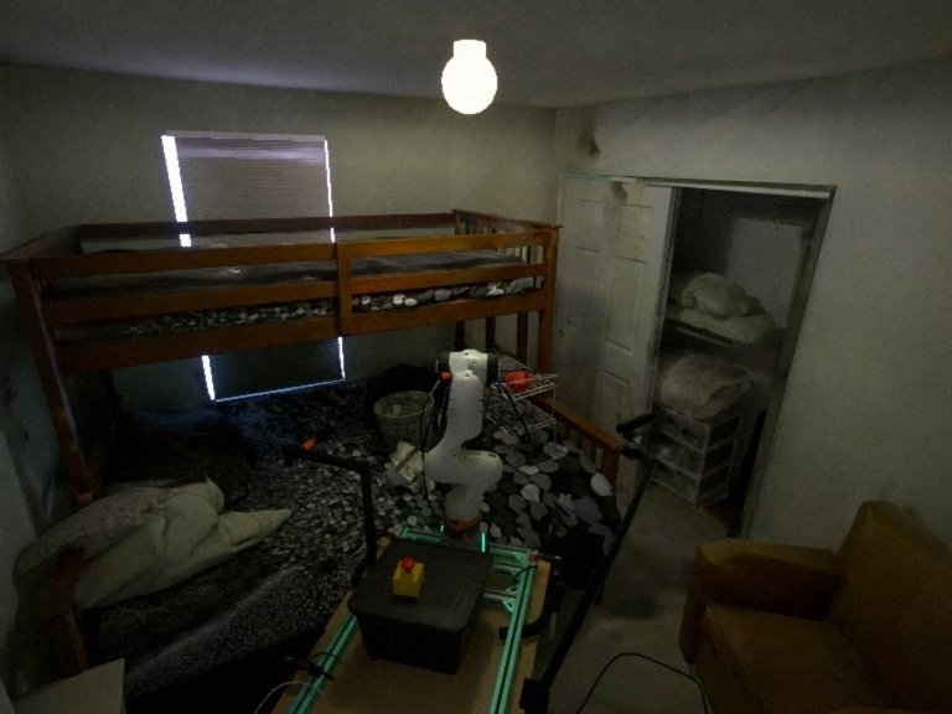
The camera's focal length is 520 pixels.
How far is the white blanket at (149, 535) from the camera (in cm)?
181.0
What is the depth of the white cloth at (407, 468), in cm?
215.8
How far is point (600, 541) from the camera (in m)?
2.394
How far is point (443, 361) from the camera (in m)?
1.713
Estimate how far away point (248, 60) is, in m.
1.962
